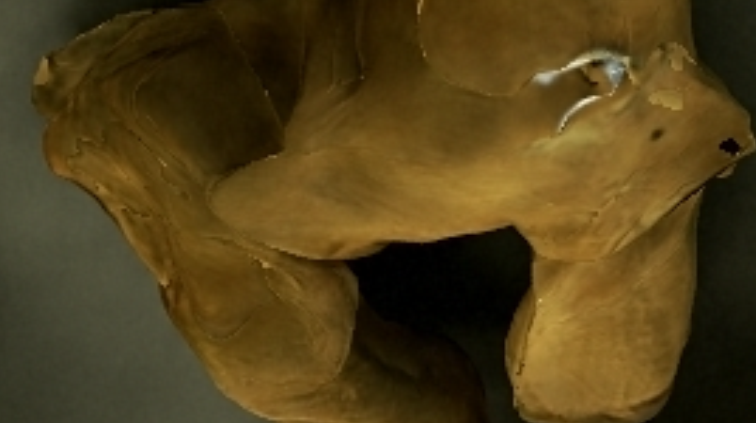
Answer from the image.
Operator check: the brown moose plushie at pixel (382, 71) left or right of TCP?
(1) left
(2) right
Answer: 1
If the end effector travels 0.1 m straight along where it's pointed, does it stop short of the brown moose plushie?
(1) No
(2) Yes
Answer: 1
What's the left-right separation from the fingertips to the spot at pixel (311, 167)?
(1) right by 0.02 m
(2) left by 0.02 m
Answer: 2
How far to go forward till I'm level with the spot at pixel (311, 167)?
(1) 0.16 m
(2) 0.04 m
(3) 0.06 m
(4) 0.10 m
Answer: 3
